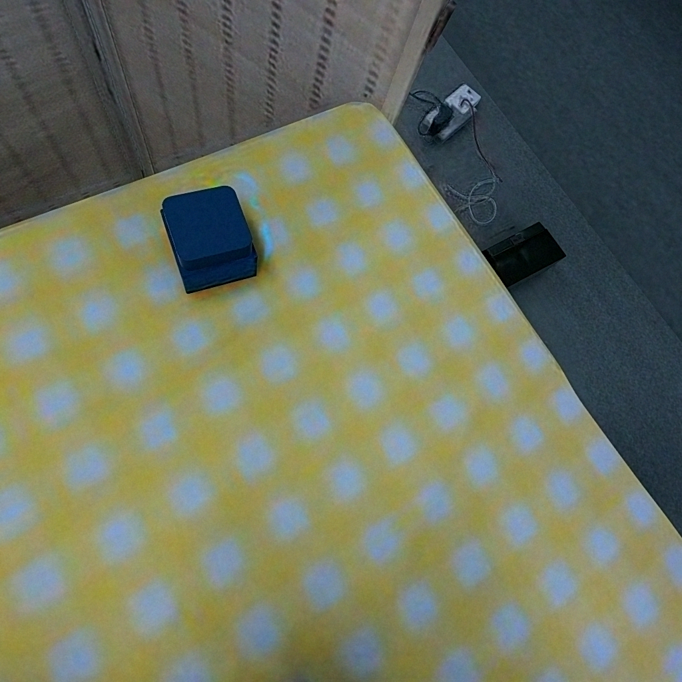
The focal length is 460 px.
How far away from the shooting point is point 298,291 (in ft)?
1.41

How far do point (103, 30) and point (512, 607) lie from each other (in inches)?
34.77

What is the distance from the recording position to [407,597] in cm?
36.7

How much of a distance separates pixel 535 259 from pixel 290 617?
1190mm

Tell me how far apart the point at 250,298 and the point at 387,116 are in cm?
37.6

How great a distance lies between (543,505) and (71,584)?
1.253ft

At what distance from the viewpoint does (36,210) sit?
0.89 metres

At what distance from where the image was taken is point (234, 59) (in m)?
0.64

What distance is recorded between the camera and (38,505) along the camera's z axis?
1.107ft

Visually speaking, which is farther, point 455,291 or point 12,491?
point 455,291

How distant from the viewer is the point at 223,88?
69.8 cm

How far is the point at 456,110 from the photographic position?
1518 mm

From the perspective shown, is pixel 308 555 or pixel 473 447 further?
pixel 473 447

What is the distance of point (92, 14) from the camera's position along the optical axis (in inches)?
25.86

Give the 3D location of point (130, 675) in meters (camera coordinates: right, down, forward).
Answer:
(-0.145, 0.230, 0.317)

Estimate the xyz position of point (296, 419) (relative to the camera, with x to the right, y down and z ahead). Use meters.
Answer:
(-0.038, 0.067, 0.393)
